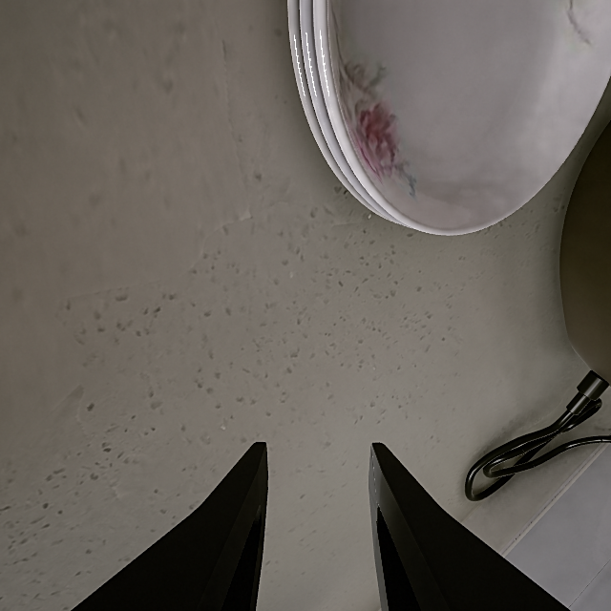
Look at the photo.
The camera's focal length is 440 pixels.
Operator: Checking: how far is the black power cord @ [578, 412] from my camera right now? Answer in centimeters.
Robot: 36.1 centimeters
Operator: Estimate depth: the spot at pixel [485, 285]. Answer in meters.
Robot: 0.273 meters
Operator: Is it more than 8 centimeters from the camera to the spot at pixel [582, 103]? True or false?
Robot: true
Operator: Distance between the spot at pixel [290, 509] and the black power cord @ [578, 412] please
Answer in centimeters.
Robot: 25.8 centimeters
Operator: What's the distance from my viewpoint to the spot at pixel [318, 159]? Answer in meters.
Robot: 0.176 meters
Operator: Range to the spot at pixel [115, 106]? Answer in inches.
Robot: 5.2 inches
